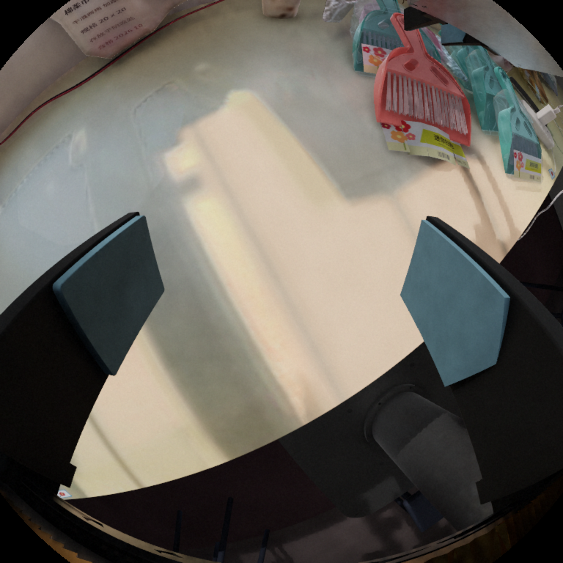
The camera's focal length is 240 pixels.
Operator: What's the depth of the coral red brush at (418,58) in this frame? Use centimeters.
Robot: 15.9 cm
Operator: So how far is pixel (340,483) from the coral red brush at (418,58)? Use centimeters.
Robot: 84.3 cm
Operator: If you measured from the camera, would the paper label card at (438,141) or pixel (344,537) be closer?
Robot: the paper label card at (438,141)
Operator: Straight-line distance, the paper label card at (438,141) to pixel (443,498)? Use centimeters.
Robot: 46.9 cm
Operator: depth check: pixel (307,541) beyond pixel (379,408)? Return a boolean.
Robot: true
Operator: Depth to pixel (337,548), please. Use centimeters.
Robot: 81.8 cm
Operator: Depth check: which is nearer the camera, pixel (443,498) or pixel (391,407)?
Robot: pixel (443,498)
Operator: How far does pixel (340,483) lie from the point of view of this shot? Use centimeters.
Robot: 46.9 cm
